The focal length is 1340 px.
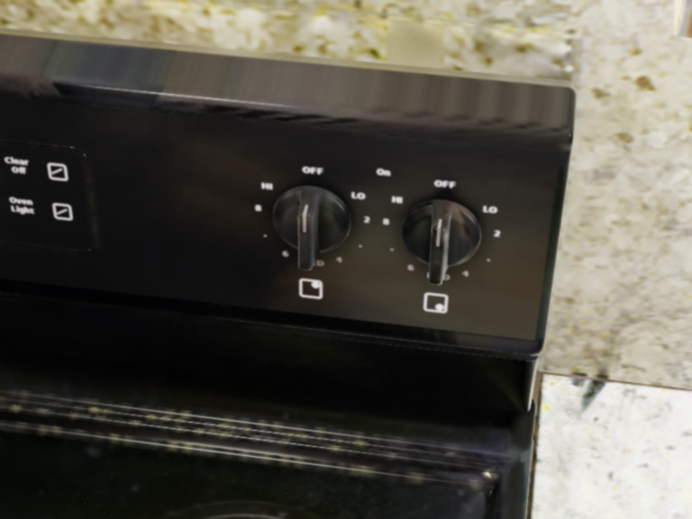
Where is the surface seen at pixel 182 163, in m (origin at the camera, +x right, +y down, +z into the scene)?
(-0.090, -0.053, 0.742)

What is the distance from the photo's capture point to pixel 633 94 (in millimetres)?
787

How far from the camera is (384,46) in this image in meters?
0.789

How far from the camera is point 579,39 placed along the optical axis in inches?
29.99

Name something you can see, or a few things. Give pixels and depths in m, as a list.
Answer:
- burner knob (426, 231): 0.732 m

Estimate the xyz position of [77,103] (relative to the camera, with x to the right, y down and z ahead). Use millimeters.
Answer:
(-146, -85, 729)

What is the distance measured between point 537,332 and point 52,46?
31.9 centimetres

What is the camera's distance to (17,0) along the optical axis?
0.807m

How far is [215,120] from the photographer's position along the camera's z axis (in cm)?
72.1

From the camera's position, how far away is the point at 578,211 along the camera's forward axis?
2.856 feet

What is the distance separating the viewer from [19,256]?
803 mm

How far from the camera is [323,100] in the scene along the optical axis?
2.336 ft

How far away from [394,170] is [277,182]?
6.6 centimetres

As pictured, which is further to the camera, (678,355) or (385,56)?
(678,355)

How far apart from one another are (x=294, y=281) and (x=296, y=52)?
139 mm

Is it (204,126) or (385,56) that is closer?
(204,126)

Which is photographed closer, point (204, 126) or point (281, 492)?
point (204, 126)

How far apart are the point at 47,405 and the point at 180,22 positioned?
0.293 meters
